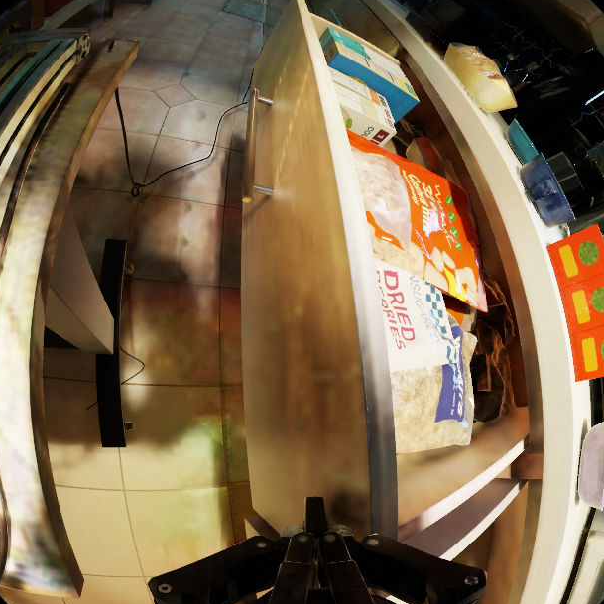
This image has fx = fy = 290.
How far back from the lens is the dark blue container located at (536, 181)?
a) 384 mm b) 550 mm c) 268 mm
c
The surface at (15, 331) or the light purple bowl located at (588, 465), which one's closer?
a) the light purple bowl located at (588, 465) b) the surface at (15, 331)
b
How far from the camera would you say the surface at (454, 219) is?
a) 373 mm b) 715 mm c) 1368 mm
a
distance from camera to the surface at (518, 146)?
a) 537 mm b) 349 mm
b
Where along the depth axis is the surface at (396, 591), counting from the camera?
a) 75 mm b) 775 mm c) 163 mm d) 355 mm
a
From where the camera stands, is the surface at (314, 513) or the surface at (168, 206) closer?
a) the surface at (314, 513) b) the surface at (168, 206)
a
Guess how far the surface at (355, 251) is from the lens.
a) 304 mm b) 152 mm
b
